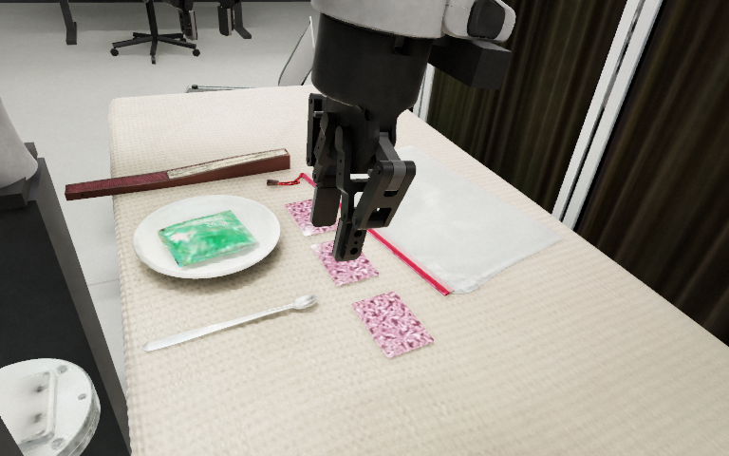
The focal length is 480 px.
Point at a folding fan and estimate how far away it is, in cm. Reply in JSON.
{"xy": [257, 165], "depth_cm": 77.2}
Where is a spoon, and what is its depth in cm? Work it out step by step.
Position in the image: (161, 343)
Opposite edges: (142, 347), (317, 298)
Span in the image = sqrt((317 - 142)**2 + (347 - 298)**2) = 182 px
Actual span ~ 18.5 cm
Depth = focal length * actual span / span in the image = 480 * 18.5 / 182 = 48.8 cm
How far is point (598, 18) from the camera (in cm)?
84.3
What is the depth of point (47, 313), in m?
0.78
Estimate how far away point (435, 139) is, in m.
0.95
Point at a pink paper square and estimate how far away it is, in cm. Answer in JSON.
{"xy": [411, 335], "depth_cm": 51.2}
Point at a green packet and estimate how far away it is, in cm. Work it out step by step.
Position in the image: (197, 245)
Opposite edges: (167, 248), (244, 227)
Span in the image = sqrt((244 - 167)**2 + (248 - 227)**2) = 80 px
Actual span ~ 10.0 cm
Depth = focal length * actual span / span in the image = 480 * 10.0 / 80 = 60.0 cm
